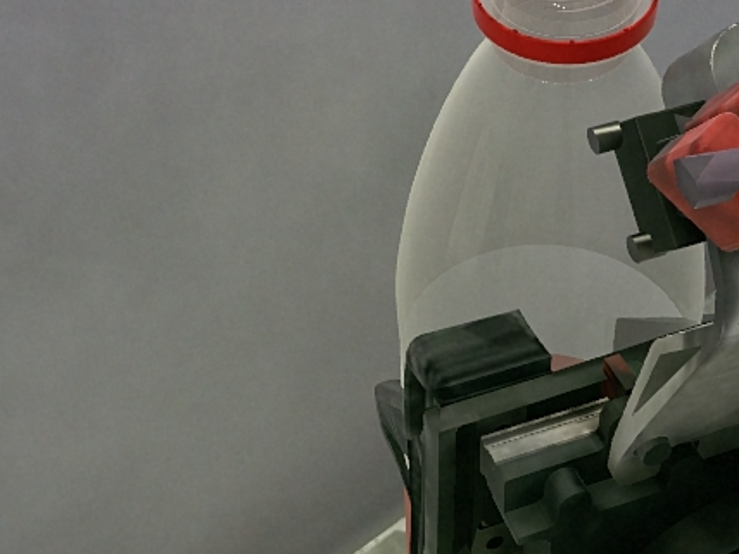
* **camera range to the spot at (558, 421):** 11.4 inches
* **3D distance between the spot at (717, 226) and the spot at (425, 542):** 3.8 inches
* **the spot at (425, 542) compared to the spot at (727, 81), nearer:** the spot at (727, 81)
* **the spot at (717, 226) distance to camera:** 9.4 inches
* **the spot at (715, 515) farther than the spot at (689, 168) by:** 2.7 inches
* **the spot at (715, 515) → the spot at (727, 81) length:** 3.1 inches
